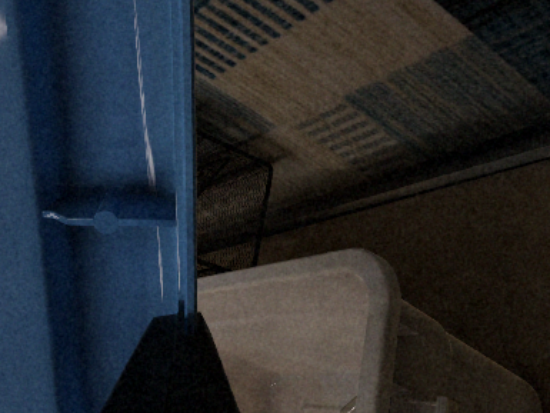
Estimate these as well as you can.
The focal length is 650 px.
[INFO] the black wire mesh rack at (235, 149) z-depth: 604 mm
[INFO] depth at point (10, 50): 84 mm
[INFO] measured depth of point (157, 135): 96 mm
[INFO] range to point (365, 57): 507 mm
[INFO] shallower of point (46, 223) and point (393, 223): Point (46, 223)
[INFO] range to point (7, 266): 97 mm
